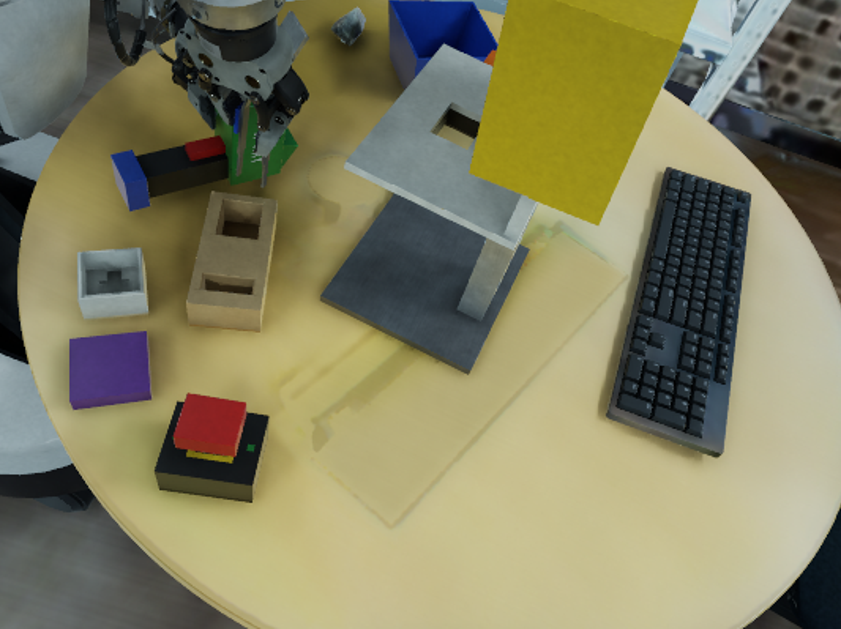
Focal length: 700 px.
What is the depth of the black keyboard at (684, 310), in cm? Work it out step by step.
Real span ≈ 13.0 cm
Endpoints: (632, 298), (738, 323)
Span in the image = √((738 − 632)² + (323 − 298)²) = 109 px
Depth = focal length × real span / span in the image = 700 × 13.0 / 109 = 83.5 cm
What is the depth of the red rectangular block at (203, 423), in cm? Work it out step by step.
Real span ≈ 5.0 cm
Endpoints: (178, 419), (242, 430)
Span in the image = √((242 − 178)² + (430 − 419)²) = 65 px
Depth = focal length × real span / span in the image = 700 × 5.0 / 65 = 53.8 cm
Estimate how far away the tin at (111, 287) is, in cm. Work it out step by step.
Real span ≈ 6.7 cm
Endpoints: (109, 249), (114, 316)
Span in the image = √((114 − 109)² + (316 − 249)²) = 67 px
Depth = focal length × real span / span in the image = 700 × 6.7 / 67 = 70.0 cm
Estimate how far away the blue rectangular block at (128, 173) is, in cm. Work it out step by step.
Real span ≈ 6.0 cm
Endpoints: (123, 151), (138, 209)
Span in the image = √((138 − 123)² + (209 − 151)²) = 60 px
Depth = focal length × real span / span in the image = 700 × 6.0 / 60 = 70.0 cm
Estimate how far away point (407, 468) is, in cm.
66.7
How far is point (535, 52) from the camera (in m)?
0.443
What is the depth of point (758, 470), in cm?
75.7
